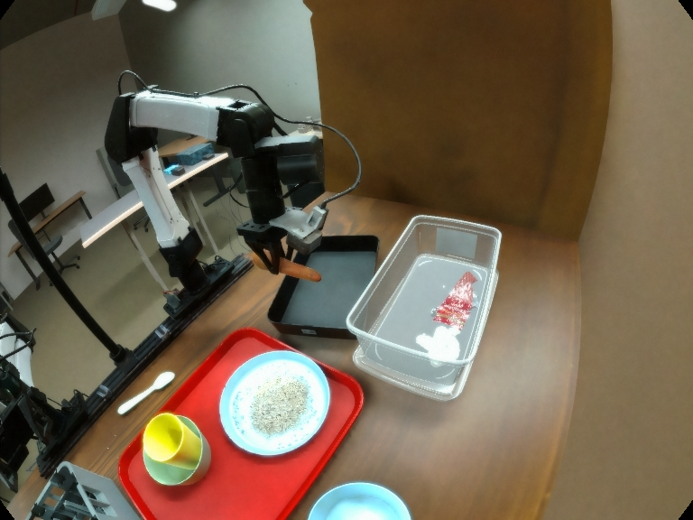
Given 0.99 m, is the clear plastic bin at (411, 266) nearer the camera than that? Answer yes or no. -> yes
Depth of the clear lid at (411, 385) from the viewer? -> 0.414 m
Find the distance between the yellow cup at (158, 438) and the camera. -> 0.317 m
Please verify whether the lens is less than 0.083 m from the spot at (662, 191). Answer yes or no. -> no
